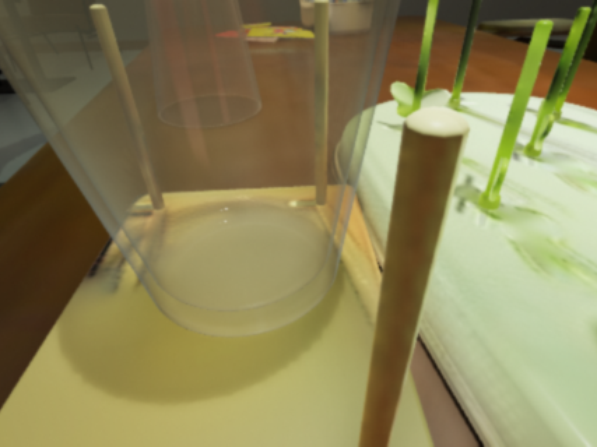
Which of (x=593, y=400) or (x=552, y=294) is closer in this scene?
(x=593, y=400)

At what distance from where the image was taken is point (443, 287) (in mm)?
122

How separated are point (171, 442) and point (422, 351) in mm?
84

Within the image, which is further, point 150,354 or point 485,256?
point 485,256

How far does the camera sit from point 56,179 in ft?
0.783

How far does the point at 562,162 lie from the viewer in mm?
185

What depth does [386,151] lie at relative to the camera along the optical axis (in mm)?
202

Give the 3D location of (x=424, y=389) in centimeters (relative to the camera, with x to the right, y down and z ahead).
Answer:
(4.0, 5.3, 11.5)

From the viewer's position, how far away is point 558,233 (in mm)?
138

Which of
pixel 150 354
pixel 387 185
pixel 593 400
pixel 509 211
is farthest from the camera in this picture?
pixel 387 185

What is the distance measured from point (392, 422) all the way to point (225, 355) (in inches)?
2.47

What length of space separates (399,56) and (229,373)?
517mm

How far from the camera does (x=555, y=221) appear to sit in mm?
144

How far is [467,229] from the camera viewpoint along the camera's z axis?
0.142 m

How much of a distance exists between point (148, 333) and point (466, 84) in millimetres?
401

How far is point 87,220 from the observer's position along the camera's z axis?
19.9 centimetres

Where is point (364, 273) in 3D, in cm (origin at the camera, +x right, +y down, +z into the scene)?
(2.4, 1.8, 13.3)

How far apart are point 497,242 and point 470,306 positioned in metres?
0.037

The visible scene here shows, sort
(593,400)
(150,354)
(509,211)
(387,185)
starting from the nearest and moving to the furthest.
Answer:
(593,400)
(150,354)
(509,211)
(387,185)

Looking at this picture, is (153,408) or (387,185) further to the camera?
(387,185)

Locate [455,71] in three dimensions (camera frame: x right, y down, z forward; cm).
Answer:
(18.9, -18.2, 43.1)

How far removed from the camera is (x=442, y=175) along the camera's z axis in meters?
0.030
